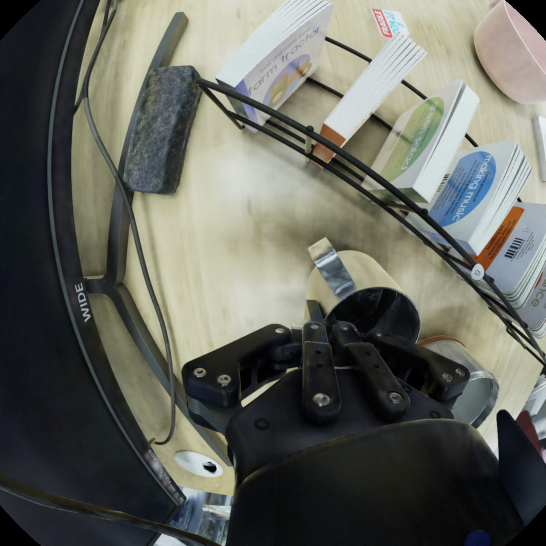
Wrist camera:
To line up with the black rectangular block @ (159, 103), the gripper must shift left.
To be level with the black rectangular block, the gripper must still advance 4.3 cm.
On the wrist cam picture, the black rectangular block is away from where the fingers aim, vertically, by 17.1 cm up.
